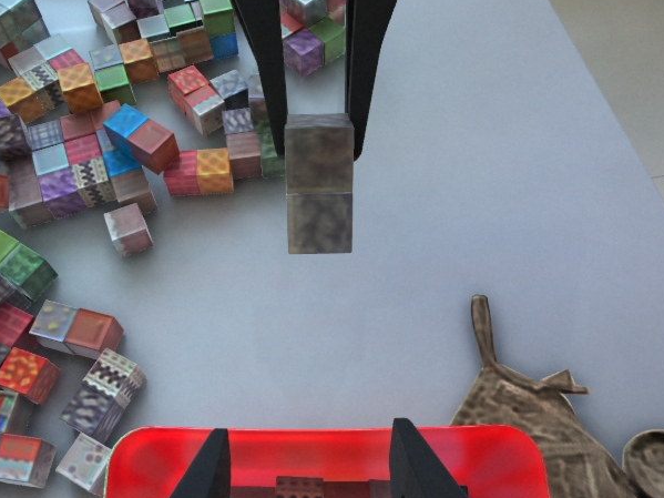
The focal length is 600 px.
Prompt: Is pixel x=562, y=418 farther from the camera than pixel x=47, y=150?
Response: No.

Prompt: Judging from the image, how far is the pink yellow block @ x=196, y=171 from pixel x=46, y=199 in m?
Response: 0.09

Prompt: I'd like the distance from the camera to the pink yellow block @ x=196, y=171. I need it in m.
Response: 0.36

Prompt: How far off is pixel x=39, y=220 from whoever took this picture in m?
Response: 0.35

